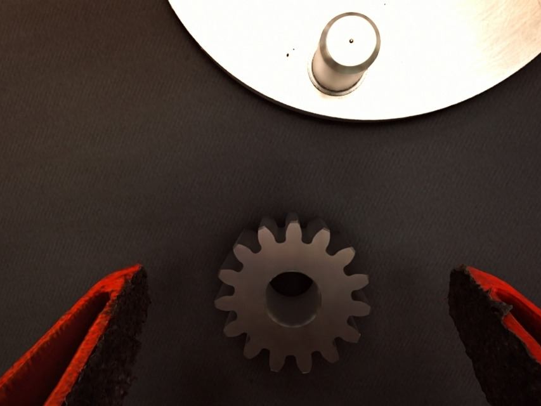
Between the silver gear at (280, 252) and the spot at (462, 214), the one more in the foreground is the silver gear at (280, 252).
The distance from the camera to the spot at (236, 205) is 13.6 cm.
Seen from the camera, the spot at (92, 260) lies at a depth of 14.0 cm.
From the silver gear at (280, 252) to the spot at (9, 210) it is 9.6 cm.
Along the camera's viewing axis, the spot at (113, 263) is 13.9 cm out.
